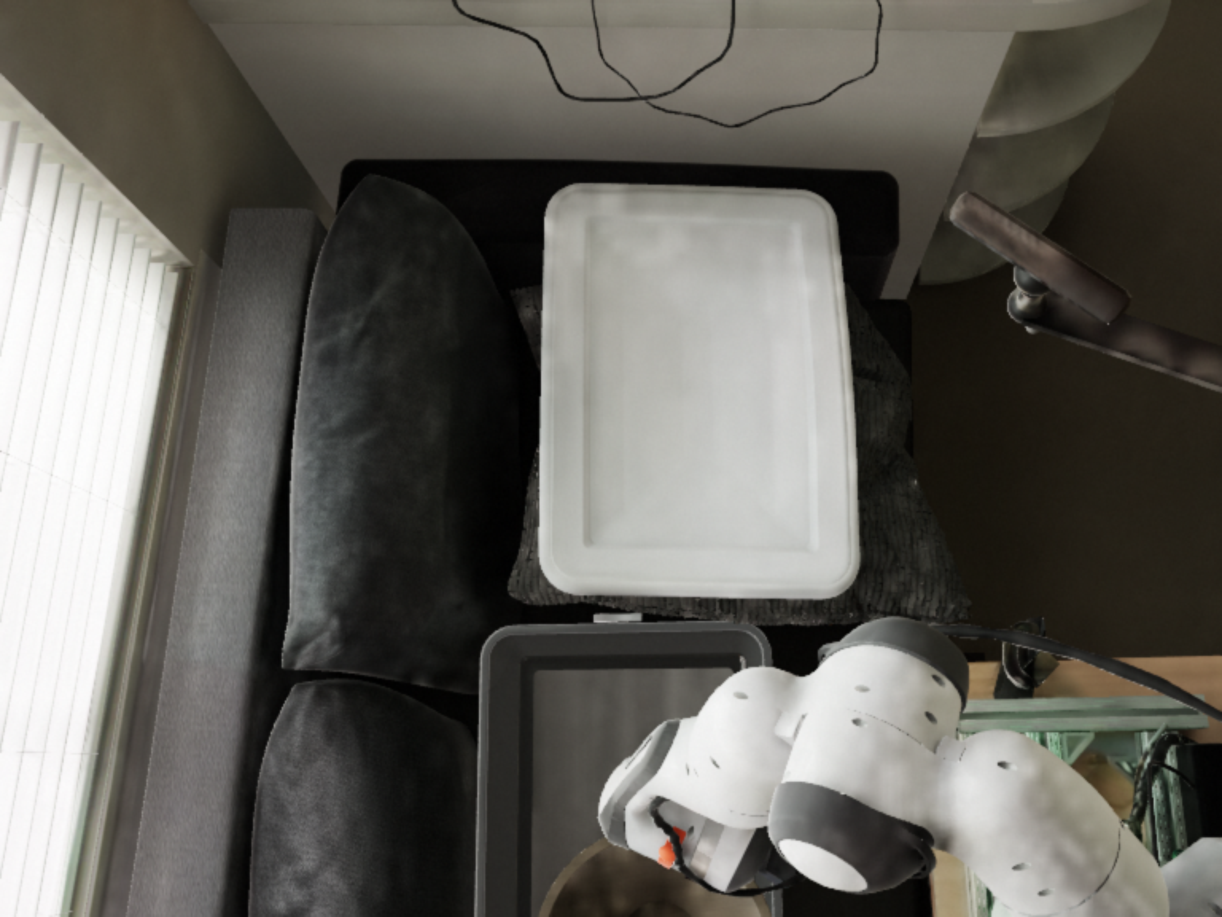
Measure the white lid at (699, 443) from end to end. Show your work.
Physical size ≈ 58.0 cm
Edges: (699, 186), (699, 597)
Size in the image = 597 - 186 = 411 px
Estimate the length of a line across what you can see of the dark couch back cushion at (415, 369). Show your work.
Physical size ≈ 66.3 cm
Edges: (400, 681), (424, 191)
Size in the image = sqrt((424 - 400)^2 + (681 - 191)^2) = 491 px
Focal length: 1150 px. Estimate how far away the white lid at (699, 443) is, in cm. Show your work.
Distance = focal length * physical size / size in the image = 1150 * 58.0 / 411 = 162.3 cm
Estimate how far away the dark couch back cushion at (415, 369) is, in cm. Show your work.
Distance = focal length * physical size / size in the image = 1150 * 66.3 / 491 = 155.3 cm
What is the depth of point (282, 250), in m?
1.566
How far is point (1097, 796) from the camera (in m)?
0.844
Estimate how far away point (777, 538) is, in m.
1.484
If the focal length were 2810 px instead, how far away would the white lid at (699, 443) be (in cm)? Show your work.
Distance = focal length * physical size / size in the image = 2810 * 58.0 / 411 = 396.5 cm
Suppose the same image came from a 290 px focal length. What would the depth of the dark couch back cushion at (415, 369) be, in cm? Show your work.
Distance = focal length * physical size / size in the image = 290 * 66.3 / 491 = 39.2 cm
